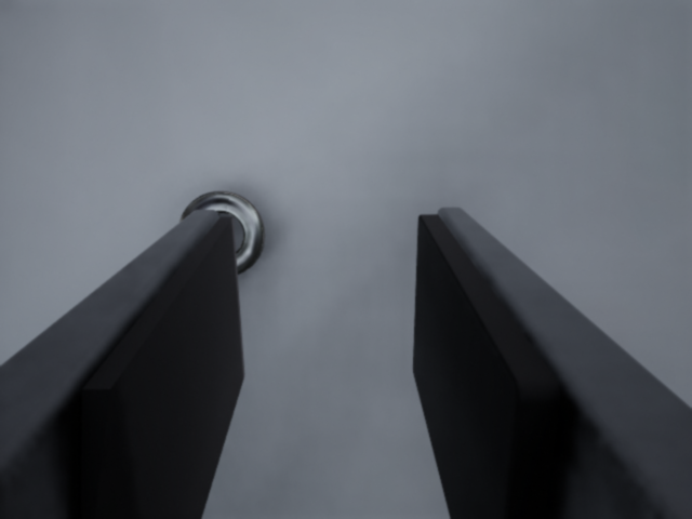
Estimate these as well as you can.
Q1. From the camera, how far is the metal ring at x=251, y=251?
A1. Approximately 12.7 centimeters.

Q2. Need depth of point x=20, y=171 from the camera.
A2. 13.1 centimeters from the camera.

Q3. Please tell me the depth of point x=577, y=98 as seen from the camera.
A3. About 13.0 centimeters from the camera.

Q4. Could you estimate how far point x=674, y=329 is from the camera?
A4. Looks like 13.7 centimeters.

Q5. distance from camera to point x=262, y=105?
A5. Approximately 13.0 centimeters.

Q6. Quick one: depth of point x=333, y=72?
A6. Roughly 12.9 centimeters from the viewpoint.

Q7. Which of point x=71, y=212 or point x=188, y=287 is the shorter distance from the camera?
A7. The nearer one is point x=188, y=287.

